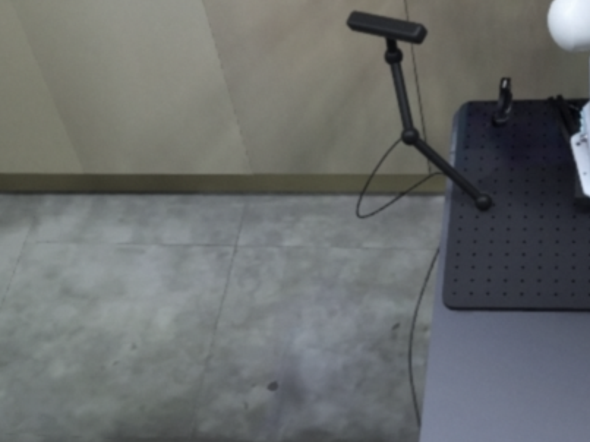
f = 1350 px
So how far is pixel (400, 204) from pixel (478, 53) in m? Leave out the unit.
0.61
What distance is pixel (400, 204) from the camera at in m? Leave out the unit.
3.57
How far from the camera would you say pixel (129, 366) is in m? Leave out the unit.
3.38
